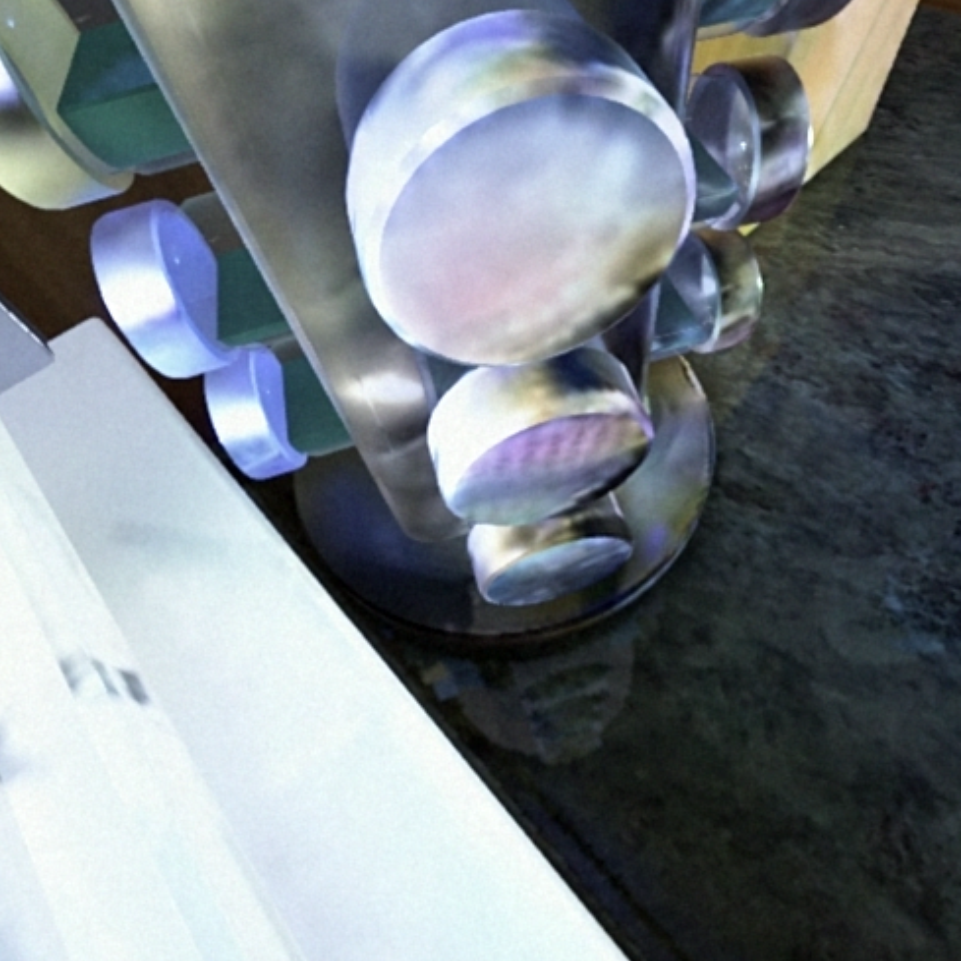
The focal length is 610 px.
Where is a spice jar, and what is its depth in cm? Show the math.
Location: (549, 140)
Opposite edges: (346, 170), (685, 135)
Apparent size = √((685 − 346)² + (170 − 135)²) = 341 px
True size ≈ 4.2 cm
Distance from the camera = focal length × true size ÷ apparent size = 610 × 4.2 ÷ 341 = 7.5 cm
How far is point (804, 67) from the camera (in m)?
0.274
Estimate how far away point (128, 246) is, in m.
0.150
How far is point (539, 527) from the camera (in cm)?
15.8
